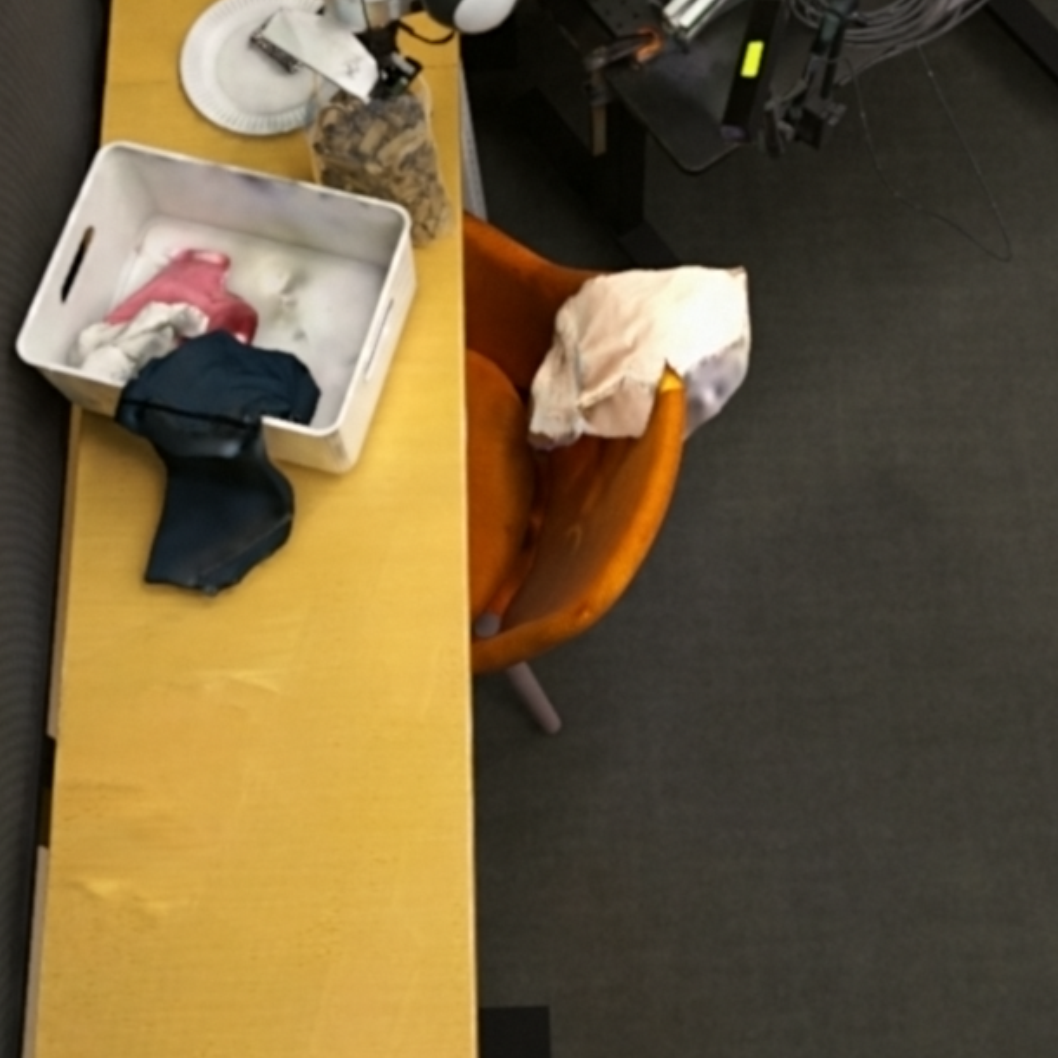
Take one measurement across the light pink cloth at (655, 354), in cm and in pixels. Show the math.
Real size ≈ 25.0 cm
Endpoints: (544, 362), (749, 349)
Apparent size = √((749 - 544)² + (362 - 349)²) = 205 px
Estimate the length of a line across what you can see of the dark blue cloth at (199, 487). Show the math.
Real size ≈ 29.1 cm
Endpoints: (177, 587), (233, 335)
Apparent size = √((233 - 177)² + (587 - 335)²) = 258 px
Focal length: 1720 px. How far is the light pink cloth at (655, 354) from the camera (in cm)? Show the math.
Depth = focal length × real size / apparent size = 1720 × 25.0 / 205 = 209.8 cm
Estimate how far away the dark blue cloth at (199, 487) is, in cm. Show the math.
Depth = focal length × real size / apparent size = 1720 × 29.1 / 258 = 194.0 cm
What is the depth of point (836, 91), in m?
3.01
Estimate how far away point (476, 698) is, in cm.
263.6
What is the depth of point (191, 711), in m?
1.90
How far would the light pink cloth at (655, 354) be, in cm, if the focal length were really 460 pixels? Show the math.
Depth = focal length × real size / apparent size = 460 × 25.0 / 205 = 56.1 cm
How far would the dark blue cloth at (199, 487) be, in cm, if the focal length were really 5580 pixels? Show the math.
Depth = focal length × real size / apparent size = 5580 × 29.1 / 258 = 629.4 cm
